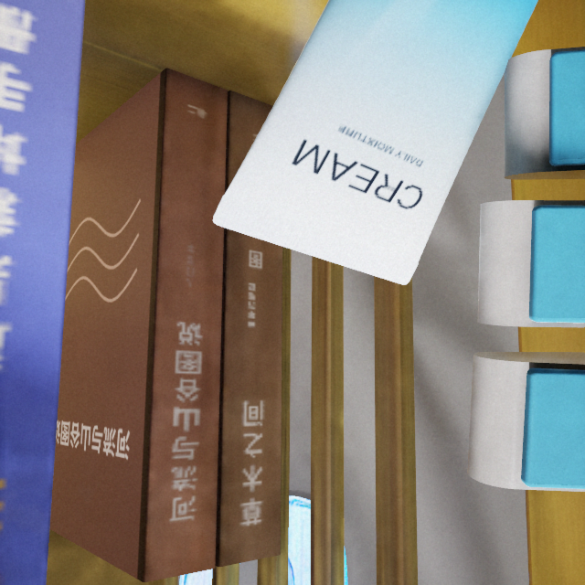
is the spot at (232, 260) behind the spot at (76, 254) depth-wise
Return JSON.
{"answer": false}
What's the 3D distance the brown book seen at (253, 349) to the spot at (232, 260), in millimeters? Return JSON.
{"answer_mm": 52}
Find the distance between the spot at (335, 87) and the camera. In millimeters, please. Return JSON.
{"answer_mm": 119}
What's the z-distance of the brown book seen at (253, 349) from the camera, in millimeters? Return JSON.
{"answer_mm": 349}
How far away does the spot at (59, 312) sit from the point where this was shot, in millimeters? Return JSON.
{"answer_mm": 164}
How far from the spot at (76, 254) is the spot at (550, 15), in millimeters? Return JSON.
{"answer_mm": 317}
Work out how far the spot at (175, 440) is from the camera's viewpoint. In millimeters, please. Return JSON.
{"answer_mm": 314}
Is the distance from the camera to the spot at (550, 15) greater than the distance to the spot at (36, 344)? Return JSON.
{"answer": true}
